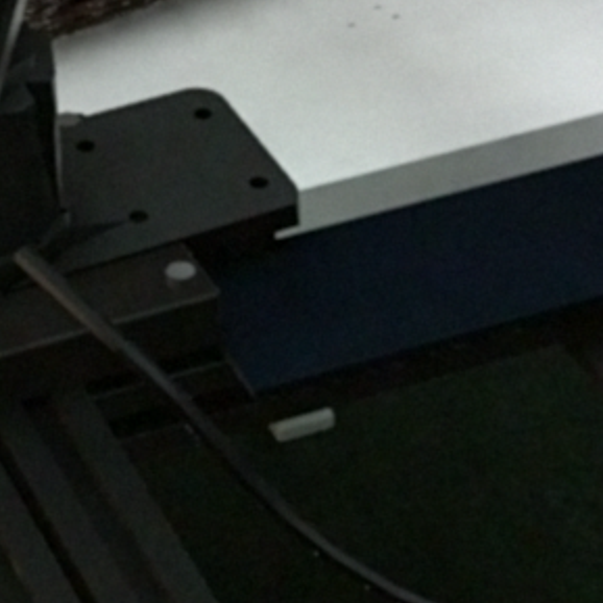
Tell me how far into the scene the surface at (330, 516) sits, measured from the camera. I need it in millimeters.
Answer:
Approximately 2172 millimetres.
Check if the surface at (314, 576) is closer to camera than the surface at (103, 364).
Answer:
no
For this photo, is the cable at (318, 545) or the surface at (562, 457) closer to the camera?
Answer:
The cable at (318, 545) is nearer.
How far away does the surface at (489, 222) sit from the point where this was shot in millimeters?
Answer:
1065 millimetres, roughly.
